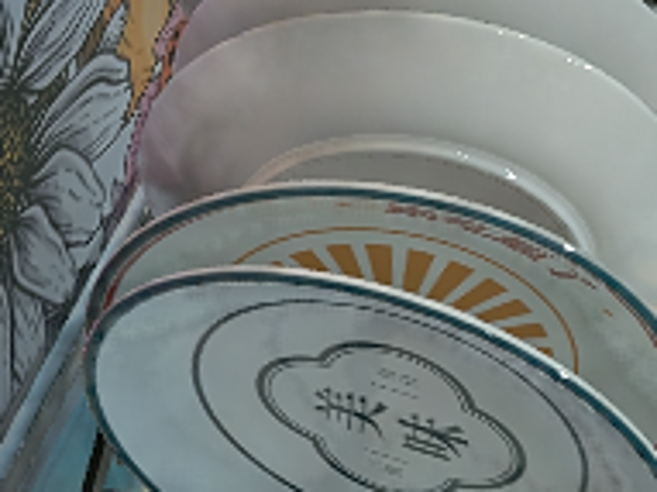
The depth of point (x=153, y=163) is 596 mm.
From where the picture was taken, point (x=469, y=304) is about 543 mm away.
In the real scene, the white plate near (x=455, y=421) and point (x=462, y=393) are separated by 17 mm, point to point.
The depth of point (x=290, y=201) is 501 mm.
The actual distance between point (x=524, y=80) and point (x=290, y=256) is close to 93 mm.
The picture puts the white plate near (x=455, y=421) at a depth of 530 mm.
Point (x=428, y=46) appears at a camera distance of 523 mm.
